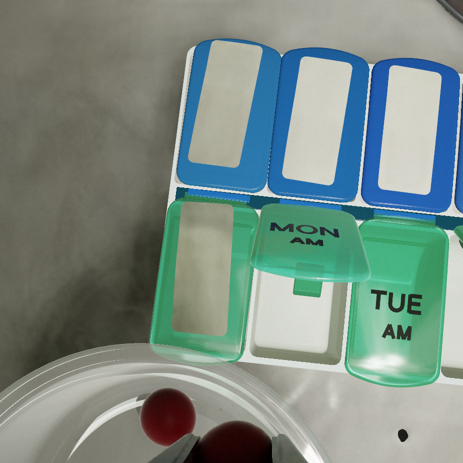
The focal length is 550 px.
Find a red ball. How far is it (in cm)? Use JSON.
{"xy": [172, 418], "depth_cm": 15.5}
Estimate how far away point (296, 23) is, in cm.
19.1
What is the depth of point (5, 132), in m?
0.186
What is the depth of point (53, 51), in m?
0.189
